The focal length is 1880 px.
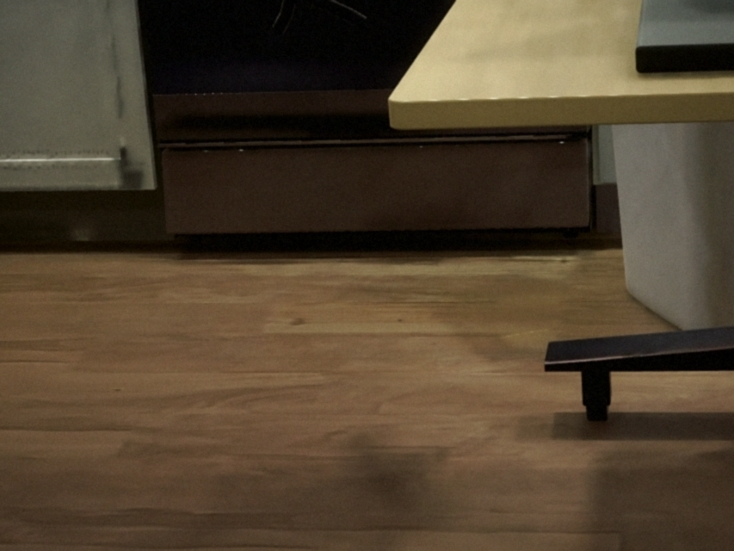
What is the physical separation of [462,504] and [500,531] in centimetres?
9.2

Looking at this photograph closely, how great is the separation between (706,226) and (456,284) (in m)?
0.53

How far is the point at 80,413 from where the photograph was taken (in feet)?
8.96

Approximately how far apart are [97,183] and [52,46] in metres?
0.26

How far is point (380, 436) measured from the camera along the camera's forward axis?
2.59m

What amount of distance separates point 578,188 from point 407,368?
22.87 inches

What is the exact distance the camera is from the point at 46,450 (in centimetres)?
261.5

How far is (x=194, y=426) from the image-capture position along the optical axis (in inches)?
104.78

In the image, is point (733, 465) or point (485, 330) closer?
point (733, 465)

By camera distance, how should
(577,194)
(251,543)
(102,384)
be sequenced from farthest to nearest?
(577,194), (102,384), (251,543)

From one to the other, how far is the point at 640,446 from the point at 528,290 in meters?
0.64

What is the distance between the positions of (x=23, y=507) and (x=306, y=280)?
2.943ft

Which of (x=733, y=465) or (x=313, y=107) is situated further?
(x=313, y=107)

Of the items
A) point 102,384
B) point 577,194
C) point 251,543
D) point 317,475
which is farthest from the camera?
point 577,194

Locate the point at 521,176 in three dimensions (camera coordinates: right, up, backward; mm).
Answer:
(266, 171, -3228)

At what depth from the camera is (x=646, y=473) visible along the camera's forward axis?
2.42 m

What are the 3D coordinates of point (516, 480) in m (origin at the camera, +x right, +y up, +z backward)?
(0.194, -0.265, -2.428)

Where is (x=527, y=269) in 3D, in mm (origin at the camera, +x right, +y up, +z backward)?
(274, 10, -3201)

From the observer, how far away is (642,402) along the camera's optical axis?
8.659 feet

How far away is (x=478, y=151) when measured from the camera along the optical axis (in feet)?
10.60

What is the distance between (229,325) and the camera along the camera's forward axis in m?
3.04

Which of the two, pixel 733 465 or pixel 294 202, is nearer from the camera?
pixel 733 465

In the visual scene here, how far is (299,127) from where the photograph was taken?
325.5 centimetres
